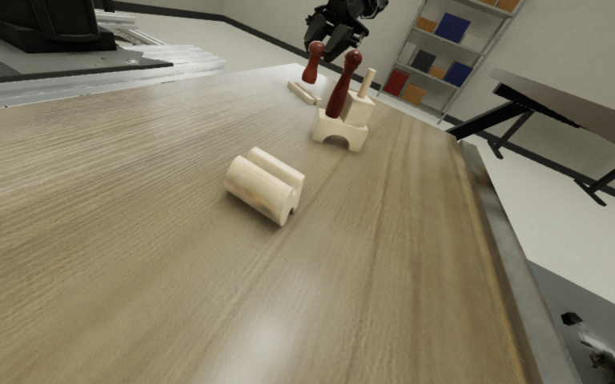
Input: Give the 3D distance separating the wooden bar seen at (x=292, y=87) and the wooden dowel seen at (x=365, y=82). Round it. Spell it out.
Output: Seven inches
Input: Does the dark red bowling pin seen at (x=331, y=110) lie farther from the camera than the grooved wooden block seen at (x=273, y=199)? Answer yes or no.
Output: Yes
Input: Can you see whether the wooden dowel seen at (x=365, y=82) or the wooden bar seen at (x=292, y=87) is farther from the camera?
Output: The wooden bar
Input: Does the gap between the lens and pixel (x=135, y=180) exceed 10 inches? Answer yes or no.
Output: No
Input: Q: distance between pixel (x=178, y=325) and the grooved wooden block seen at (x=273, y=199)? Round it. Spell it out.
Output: Three inches
